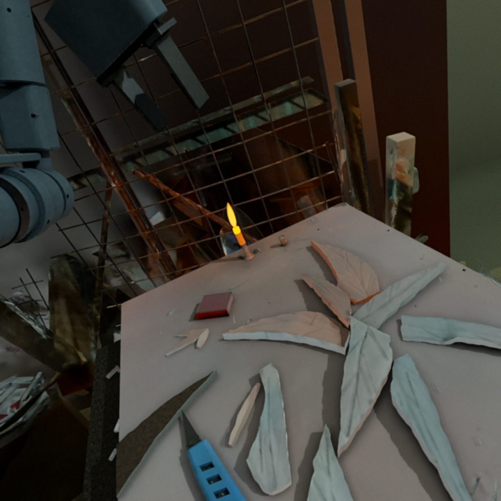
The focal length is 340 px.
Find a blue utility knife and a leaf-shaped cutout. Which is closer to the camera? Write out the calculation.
Blue utility knife: pixel (201, 454), depth ~ 33.0 cm
Leaf-shaped cutout: pixel (384, 307), depth ~ 41.2 cm
Comparison: 33.0 < 41.2
Answer: blue utility knife
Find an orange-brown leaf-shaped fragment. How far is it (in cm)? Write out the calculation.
Position in the image: (358, 284)
Edge pixels: (333, 274), (359, 257)
Apparent size = sqrt((359 - 333)**2 + (274 - 257)**2) = 31 px
Actual size ~ 4.6 cm
Depth = focal length * actual size / apparent size = 340 * 4.6 / 31 = 50.5 cm
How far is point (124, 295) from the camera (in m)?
0.823
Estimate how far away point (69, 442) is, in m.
1.056
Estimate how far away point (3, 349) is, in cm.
124.1
